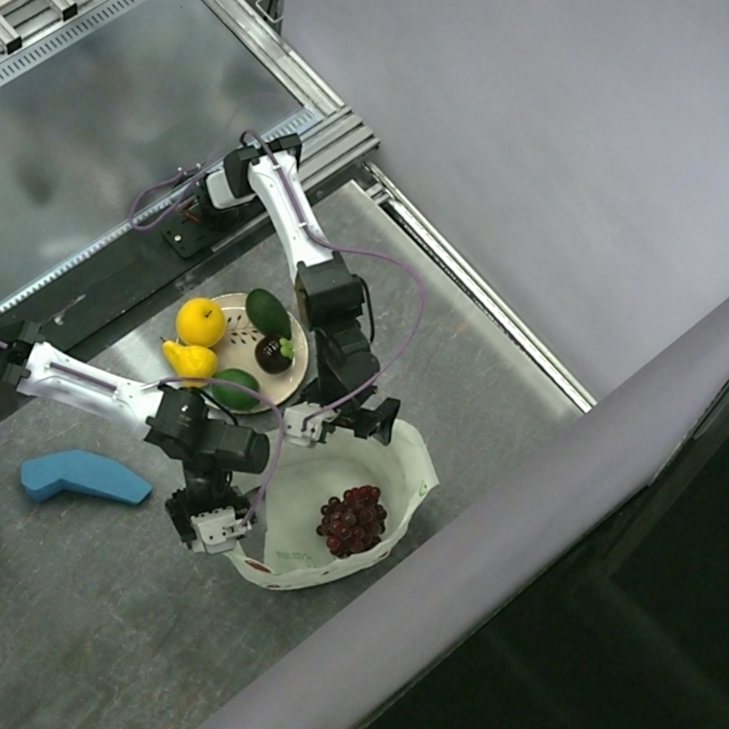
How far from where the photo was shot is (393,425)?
2.359 meters

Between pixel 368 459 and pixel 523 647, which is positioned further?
pixel 523 647

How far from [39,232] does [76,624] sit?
658 millimetres

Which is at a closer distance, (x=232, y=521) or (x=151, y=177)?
(x=232, y=521)

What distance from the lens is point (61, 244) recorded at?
259.4 cm

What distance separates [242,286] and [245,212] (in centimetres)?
13.1

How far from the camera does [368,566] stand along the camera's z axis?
7.779 feet

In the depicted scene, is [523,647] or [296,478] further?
[523,647]

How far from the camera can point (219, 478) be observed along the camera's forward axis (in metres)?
2.200

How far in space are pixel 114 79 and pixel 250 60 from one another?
240 millimetres

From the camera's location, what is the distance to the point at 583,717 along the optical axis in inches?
123.75

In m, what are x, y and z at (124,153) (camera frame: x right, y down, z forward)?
(-0.403, -0.355, 2.680)

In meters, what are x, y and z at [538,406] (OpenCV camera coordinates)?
(0.280, 0.068, 2.569)

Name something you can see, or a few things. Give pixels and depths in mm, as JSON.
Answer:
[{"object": "dark red grapes", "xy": [352, 521], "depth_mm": 2330}, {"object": "dark purple mangosteen", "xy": [279, 352], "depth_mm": 2486}, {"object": "yellow pear", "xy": [179, 355], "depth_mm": 2478}, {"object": "yellow round fruit", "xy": [205, 323], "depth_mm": 2481}, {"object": "dark green avocado", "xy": [278, 318], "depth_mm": 2521}]

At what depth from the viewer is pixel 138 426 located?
209.8cm

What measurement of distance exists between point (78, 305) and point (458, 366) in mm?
618

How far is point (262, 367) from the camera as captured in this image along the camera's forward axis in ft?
8.196

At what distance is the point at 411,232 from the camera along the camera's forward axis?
2748 millimetres
